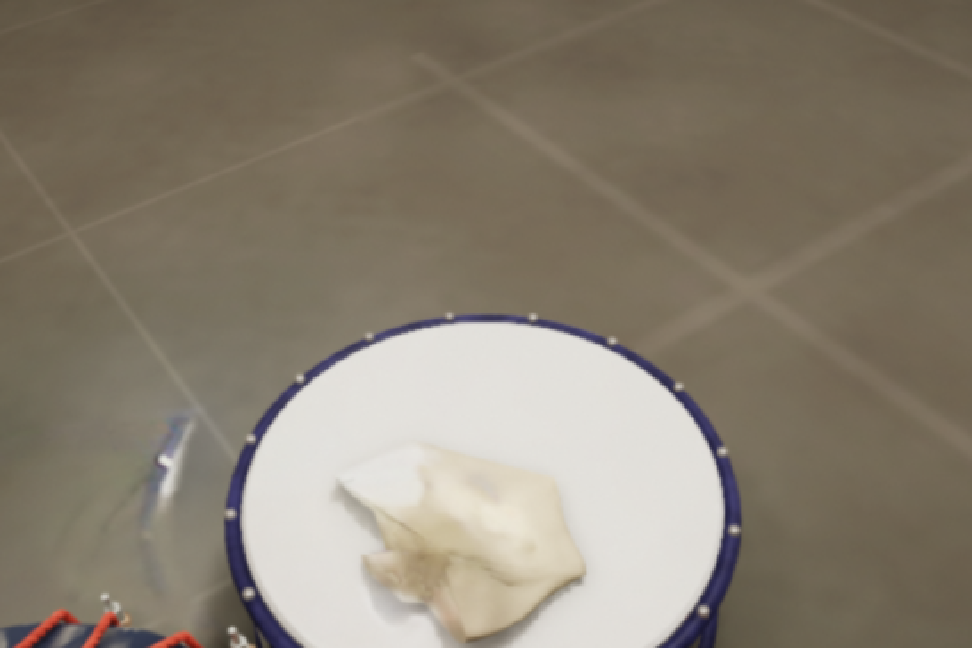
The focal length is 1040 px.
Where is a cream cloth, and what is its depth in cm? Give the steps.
Location: (429, 520)
Edge pixels: (366, 568), (560, 499)
Apparent span = sqrt((560 - 366)**2 + (568 - 499)**2) = 206 px
Real span ~ 16.0 cm
Distance from the camera = focal length * real span / apparent span = 1040 * 16.0 / 206 = 80.8 cm
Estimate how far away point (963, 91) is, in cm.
148.4
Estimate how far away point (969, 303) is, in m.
1.179
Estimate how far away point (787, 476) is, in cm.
101.9
